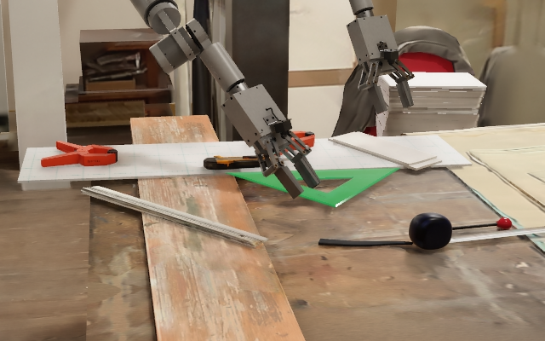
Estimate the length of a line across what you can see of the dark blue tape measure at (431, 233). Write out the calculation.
Real size ≈ 5.9 cm
Endpoints: (431, 212), (431, 249)
Size in pixels = 249 − 212 = 37 px
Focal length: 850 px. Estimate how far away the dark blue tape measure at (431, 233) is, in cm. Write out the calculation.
Distance from the camera = focal length × real size ÷ size in pixels = 850 × 5.9 ÷ 37 = 135.5 cm
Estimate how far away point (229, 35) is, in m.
2.087
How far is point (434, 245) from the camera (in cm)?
135.0
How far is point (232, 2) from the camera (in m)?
2.019
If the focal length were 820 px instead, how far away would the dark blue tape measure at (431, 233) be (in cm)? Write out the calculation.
Distance from the camera = focal length × real size ÷ size in pixels = 820 × 5.9 ÷ 37 = 130.8 cm
